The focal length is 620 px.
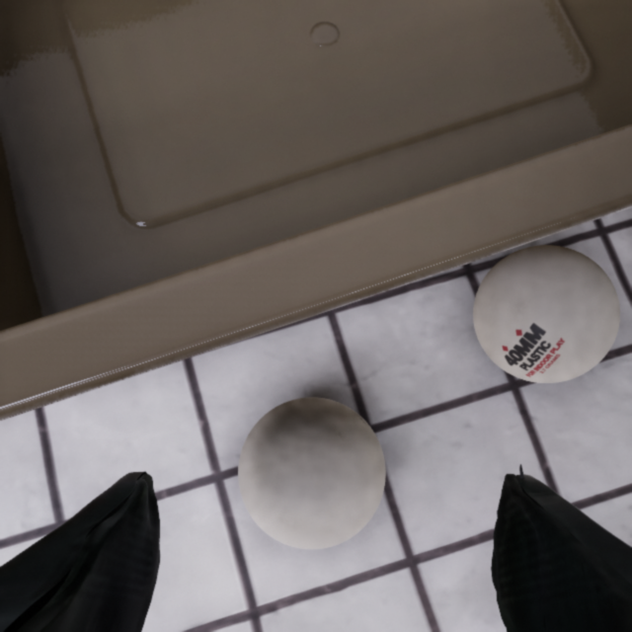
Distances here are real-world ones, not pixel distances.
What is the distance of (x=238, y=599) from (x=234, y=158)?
13.9 centimetres

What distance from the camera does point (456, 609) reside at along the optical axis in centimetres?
17.6

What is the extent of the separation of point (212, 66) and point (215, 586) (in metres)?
0.171

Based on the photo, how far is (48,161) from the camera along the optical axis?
0.212 metres

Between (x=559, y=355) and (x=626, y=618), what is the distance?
0.101 m

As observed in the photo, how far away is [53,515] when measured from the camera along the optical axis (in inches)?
7.28

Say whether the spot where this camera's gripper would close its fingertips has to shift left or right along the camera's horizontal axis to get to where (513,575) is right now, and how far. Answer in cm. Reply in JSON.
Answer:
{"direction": "right", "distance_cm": 3.1}

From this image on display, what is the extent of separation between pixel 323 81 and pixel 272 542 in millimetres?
154

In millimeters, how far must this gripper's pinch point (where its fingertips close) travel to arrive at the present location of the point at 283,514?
38

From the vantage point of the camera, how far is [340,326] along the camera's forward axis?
201 millimetres

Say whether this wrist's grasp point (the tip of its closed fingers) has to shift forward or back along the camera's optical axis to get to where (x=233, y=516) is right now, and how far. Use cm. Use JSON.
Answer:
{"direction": "forward", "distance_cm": 6.8}

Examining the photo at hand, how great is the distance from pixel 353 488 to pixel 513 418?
6.7cm

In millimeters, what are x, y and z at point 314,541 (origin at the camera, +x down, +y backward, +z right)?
(57, -157, 0)

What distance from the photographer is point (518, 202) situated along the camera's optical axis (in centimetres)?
11.3

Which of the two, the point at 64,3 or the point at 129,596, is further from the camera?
the point at 64,3

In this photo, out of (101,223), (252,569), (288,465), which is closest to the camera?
(288,465)

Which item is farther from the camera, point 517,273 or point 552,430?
point 552,430

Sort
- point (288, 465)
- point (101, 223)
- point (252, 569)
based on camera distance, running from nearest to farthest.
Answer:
point (288, 465) → point (252, 569) → point (101, 223)

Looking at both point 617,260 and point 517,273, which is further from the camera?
point 617,260

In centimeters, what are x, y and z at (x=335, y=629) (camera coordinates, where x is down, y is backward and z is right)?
(8.9, -17.7, 0.5)

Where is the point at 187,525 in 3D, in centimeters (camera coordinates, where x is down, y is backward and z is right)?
(6.3, -18.6, -3.9)

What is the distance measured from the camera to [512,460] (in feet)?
0.627

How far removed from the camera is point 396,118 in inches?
8.47

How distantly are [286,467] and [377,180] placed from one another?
10.5 cm

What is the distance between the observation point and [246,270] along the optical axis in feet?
0.360

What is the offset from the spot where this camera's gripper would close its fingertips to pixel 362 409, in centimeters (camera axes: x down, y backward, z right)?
(-0.8, -7.6, 1.1)

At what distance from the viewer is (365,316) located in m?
0.202
